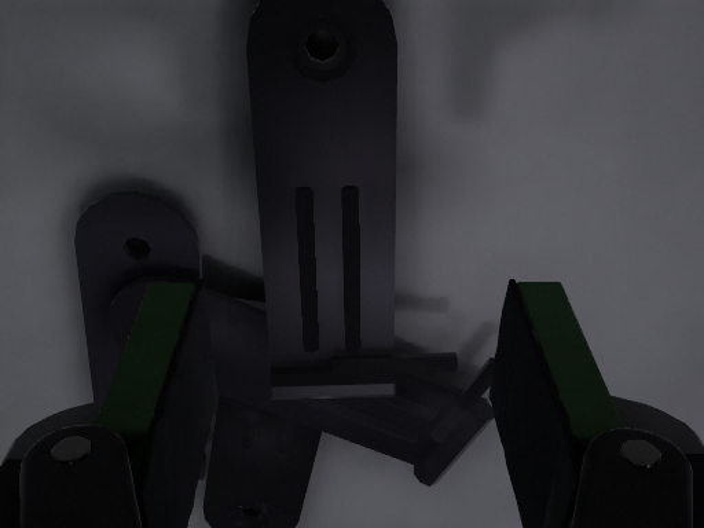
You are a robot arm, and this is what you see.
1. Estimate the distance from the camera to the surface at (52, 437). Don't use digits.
Ninety-seven millimetres
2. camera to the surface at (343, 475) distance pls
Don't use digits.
Two hundred fifty-one millimetres
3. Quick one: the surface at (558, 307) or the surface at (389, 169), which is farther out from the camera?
The surface at (389, 169)
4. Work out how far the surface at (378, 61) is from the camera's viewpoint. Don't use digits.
One hundred sixty-seven millimetres
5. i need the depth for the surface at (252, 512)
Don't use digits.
Two hundred sixty-four millimetres
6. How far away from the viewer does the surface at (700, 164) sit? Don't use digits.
One hundred eighty-three millimetres
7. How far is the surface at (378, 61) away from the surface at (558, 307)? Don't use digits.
Sixty-seven millimetres
